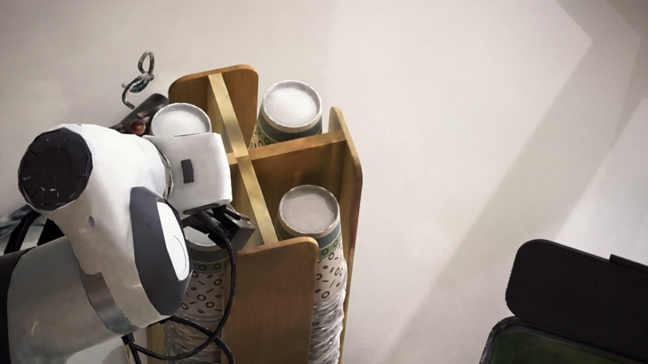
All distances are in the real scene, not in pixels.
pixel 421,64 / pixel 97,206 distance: 1.09 m
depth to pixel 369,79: 2.76 m
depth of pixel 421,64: 2.78 m
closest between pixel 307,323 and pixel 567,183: pixel 307,323
